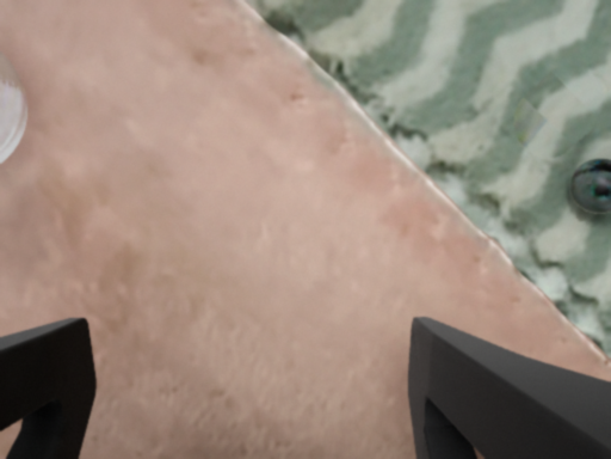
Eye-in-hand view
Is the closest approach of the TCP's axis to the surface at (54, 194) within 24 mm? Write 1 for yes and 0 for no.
0
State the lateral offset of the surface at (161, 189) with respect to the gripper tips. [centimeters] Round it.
Left: 2 cm.
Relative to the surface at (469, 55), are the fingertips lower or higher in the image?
Lower.
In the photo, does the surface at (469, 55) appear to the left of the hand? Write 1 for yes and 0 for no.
0
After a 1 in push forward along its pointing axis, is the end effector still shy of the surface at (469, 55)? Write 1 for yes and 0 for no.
1
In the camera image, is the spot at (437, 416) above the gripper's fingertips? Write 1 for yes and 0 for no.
0.
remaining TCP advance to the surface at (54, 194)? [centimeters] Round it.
4 cm.
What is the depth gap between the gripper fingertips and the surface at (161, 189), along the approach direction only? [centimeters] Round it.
4 cm.
